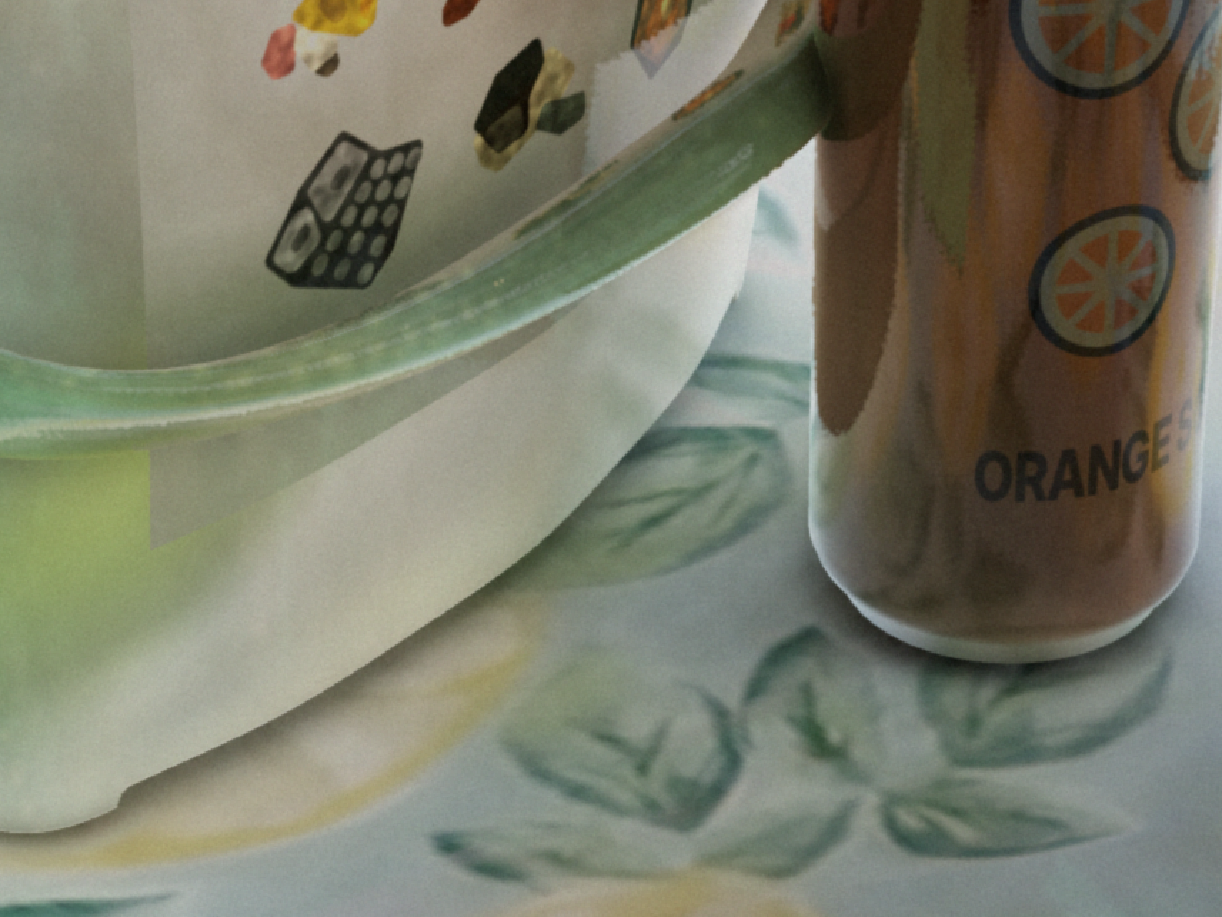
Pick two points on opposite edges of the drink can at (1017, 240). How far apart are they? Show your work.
Physical size ≈ 5.6 cm
Endpoints: (813, 239), (1218, 242)
Size in pixels = √((1218 − 813)² + (242 − 239)²) = 405 px
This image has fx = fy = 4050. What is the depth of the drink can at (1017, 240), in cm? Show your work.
Depth = focal length × physical size / size in pixels = 4050 × 5.6 / 405 = 56.0 cm
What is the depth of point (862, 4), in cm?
53.4
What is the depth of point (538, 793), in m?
0.562
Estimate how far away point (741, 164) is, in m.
0.534
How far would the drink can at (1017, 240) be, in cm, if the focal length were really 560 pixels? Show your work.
Depth = focal length × physical size / size in pixels = 560 × 5.6 / 405 = 7.7 cm
